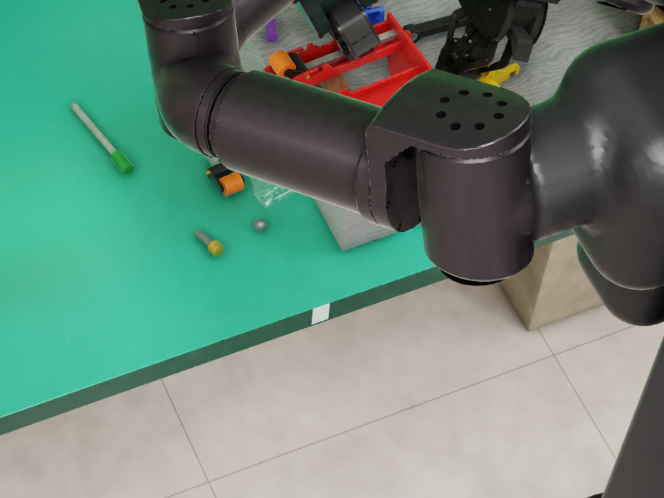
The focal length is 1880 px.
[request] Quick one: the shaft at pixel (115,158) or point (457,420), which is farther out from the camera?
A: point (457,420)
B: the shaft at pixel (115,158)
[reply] A
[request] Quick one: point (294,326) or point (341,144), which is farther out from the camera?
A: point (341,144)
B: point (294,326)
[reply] B
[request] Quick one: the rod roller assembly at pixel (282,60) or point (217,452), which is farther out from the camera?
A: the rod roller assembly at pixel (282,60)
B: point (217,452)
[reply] B
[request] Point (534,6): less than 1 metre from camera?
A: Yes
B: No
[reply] B
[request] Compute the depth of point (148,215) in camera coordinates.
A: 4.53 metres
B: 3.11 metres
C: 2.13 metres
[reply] C
